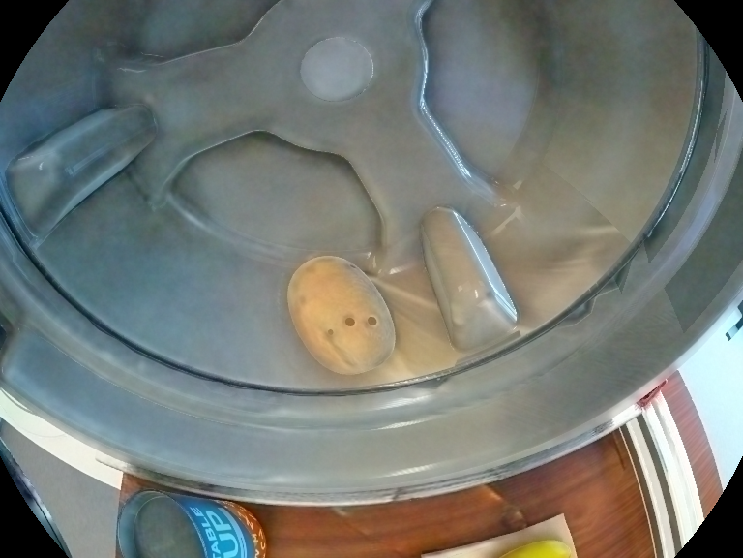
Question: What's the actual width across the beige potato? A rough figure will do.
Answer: Around 4 centimeters

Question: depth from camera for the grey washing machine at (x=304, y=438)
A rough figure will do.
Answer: Around 11 centimeters

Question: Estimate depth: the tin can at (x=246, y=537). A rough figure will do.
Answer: Around 11 centimeters

